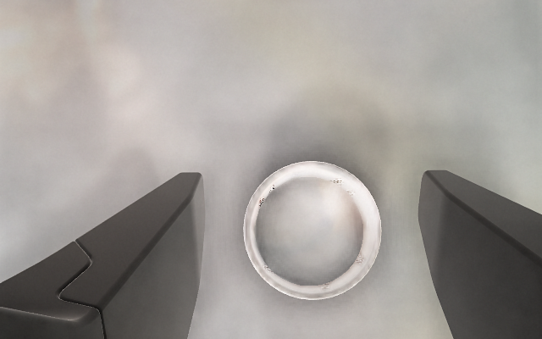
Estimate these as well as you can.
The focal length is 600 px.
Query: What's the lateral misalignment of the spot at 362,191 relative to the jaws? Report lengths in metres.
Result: Maybe 0.011 m to the right.
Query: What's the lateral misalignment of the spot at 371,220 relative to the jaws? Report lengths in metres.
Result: Maybe 0.013 m to the right.
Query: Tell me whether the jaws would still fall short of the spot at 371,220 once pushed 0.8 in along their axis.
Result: No.
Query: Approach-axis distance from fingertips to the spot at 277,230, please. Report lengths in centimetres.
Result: 1.7 cm in the pointing direction.
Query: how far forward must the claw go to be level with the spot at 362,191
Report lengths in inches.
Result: Around 0.4 in to go.
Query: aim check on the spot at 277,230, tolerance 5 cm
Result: Yes.
